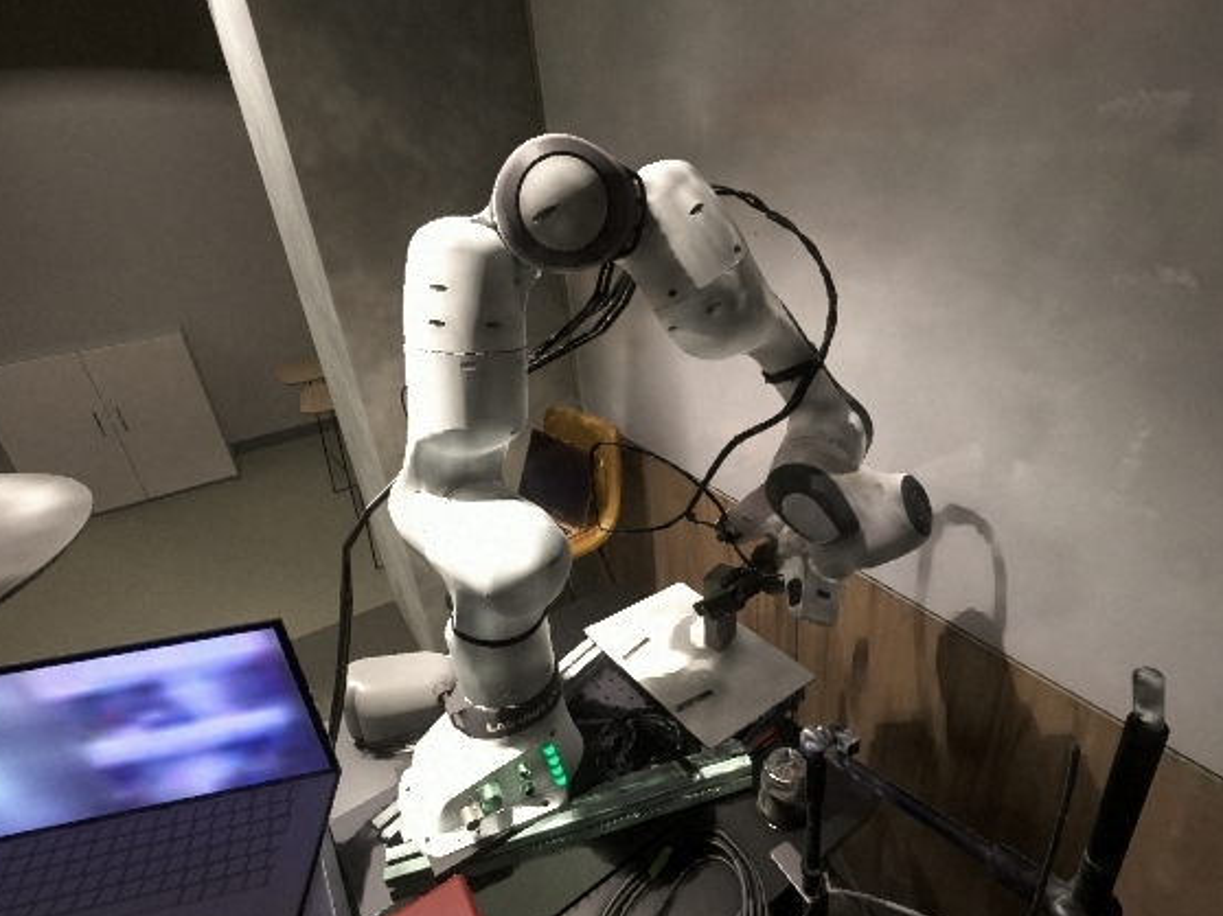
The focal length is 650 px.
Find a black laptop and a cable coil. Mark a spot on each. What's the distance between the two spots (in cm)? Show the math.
Black laptop: pixel (187, 739), depth ≈ 68.2 cm
Cable coil: pixel (746, 888), depth ≈ 70.1 cm
Offset across the image ≈ 61.0 cm
Depth offset = 70.1 − 68.2 = 1.9 cm
Straight-line distance = √(offset across the image² + depth offset²) = √(61.0² + 1.9²) = 61.0 cm
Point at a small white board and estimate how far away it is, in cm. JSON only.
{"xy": [636, 645], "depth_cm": 98.6}
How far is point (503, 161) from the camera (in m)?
1.666
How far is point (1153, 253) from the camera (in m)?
0.685
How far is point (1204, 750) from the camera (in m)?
0.796
